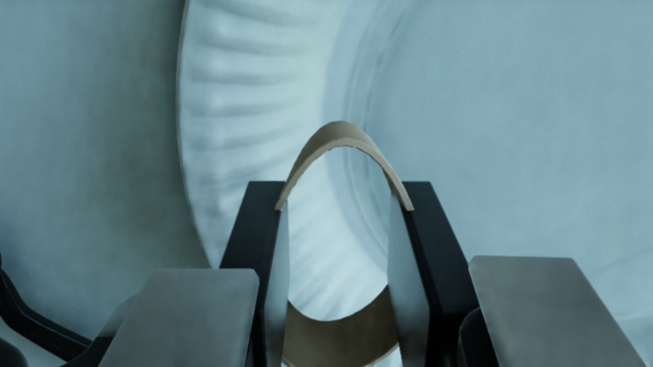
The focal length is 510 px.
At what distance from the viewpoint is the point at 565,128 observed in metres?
0.133

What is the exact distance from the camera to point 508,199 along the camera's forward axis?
144 millimetres

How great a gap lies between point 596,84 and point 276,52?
0.262 feet

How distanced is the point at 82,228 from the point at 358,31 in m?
0.105

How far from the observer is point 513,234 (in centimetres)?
15.0

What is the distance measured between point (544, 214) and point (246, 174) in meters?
0.086

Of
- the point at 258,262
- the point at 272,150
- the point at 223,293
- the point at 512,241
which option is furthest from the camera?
the point at 512,241

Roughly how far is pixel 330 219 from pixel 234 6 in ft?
0.221

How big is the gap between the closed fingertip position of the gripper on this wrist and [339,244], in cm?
5.9

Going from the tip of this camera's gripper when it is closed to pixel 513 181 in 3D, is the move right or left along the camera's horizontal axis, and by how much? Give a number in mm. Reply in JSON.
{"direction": "right", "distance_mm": 50}

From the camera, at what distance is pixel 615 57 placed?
123 mm

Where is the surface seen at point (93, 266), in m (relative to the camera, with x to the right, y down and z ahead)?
(-0.077, 0.027, 0.167)

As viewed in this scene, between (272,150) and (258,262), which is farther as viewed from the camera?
(272,150)

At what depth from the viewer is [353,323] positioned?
0.103m

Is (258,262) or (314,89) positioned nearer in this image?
(258,262)

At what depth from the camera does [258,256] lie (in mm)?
66

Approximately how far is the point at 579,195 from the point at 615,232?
0.018 metres

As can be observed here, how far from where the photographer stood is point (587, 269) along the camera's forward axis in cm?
15.5

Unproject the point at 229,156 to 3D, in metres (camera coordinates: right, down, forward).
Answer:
(-0.024, -0.007, 0.125)

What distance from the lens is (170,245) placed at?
6.34 inches

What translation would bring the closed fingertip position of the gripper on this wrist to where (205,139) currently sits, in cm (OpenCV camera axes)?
(-3.1, -1.9, 2.6)

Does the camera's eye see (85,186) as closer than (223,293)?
No

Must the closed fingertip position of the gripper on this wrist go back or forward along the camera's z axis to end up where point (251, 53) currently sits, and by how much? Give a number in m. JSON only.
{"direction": "forward", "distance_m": 0.021}

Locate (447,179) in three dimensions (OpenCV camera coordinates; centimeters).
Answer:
(3.4, -0.1, 14.2)

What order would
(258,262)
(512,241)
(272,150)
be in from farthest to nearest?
1. (512,241)
2. (272,150)
3. (258,262)

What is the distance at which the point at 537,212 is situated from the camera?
14.6 centimetres

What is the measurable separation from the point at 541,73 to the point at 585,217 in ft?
0.156
